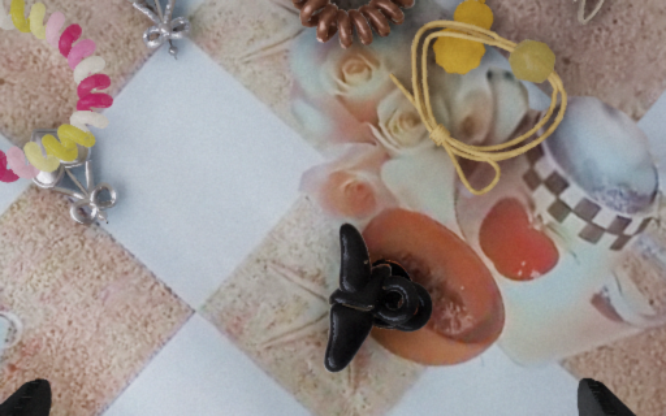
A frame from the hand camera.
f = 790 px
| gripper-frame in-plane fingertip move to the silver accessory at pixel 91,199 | left 2.9 inches / down 0.8 inches |
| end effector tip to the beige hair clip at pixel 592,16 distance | 6.7 inches |
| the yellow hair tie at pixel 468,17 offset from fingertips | right 1.9 inches / up 1.1 inches / forward 5.5 inches |
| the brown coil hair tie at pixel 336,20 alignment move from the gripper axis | right 0.2 inches / up 1.2 inches |
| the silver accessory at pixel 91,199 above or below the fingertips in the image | above |
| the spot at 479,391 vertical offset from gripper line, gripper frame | down 2.9 inches |
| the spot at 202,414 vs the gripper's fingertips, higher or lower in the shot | lower |
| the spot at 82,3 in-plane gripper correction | left 3.2 inches / up 1.2 inches |
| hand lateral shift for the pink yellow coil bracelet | left 3.4 inches |
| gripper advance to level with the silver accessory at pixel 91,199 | 4.0 inches |
